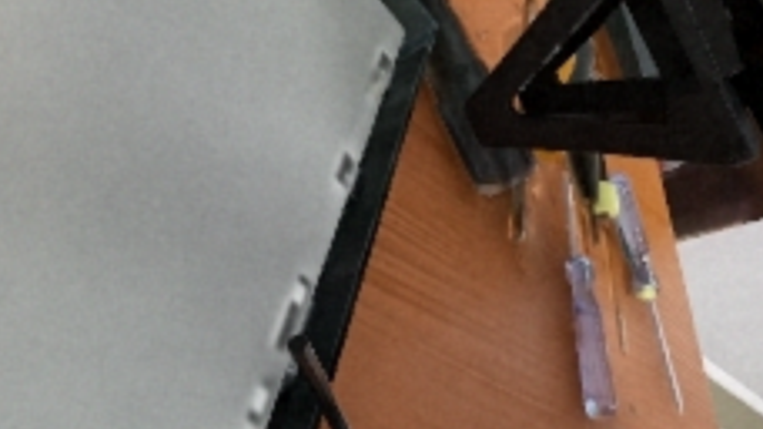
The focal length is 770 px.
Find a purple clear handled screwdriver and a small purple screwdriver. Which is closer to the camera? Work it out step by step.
Purple clear handled screwdriver: pixel (577, 266), depth ~ 27.9 cm
Small purple screwdriver: pixel (640, 256), depth ~ 33.2 cm
Compare the depths: 27.9 < 33.2
Closer: purple clear handled screwdriver
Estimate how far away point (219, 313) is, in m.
0.127
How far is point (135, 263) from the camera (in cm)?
11.8
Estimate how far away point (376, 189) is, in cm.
17.5
